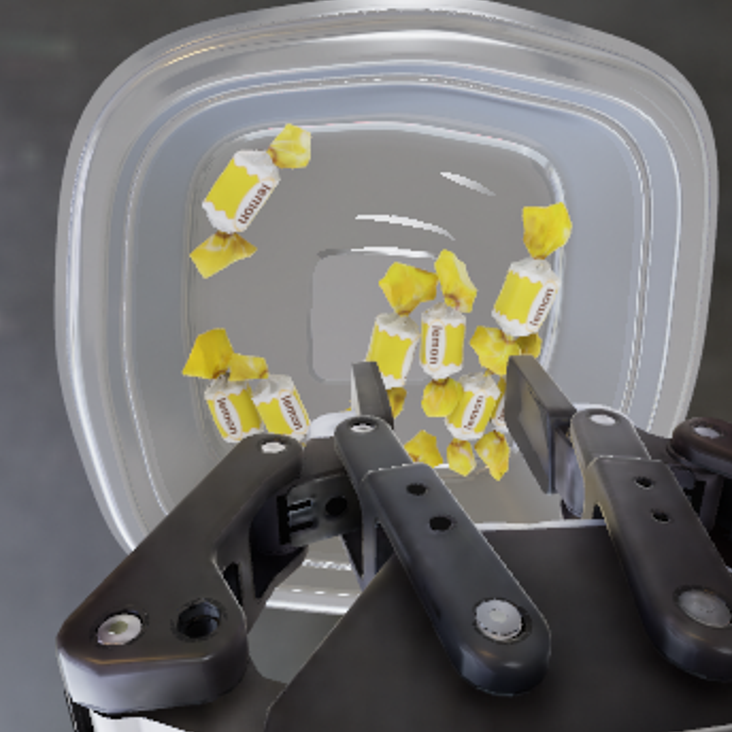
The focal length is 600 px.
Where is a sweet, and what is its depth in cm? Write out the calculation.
Position in the image: (518, 309)
Opposite edges: (492, 369), (560, 202)
Apparent span = √((560 − 492)² + (369 − 202)²) = 180 px
True span ≈ 5.9 cm
Distance = focal length × true span / apparent span = 600 × 5.9 / 180 = 19.7 cm
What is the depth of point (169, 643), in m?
0.07
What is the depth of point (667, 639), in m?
0.07
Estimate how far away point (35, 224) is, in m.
0.20
